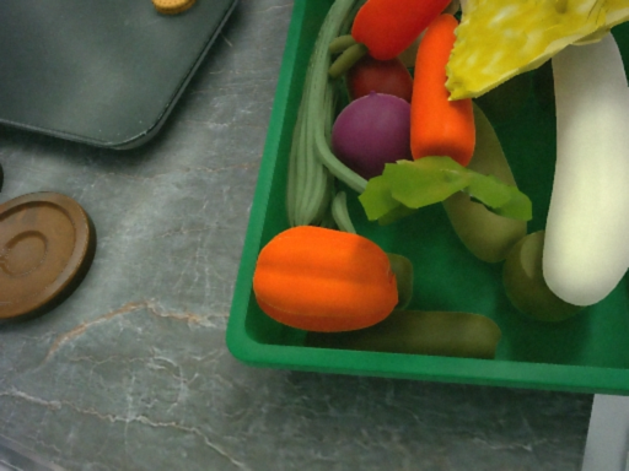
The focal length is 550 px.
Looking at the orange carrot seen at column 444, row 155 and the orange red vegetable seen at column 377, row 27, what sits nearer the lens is the orange carrot.
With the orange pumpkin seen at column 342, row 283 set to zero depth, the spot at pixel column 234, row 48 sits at twenty-three centimetres.
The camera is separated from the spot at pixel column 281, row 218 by thirty-seven centimetres.
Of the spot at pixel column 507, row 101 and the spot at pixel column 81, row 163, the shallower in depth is the spot at pixel column 507, row 101.
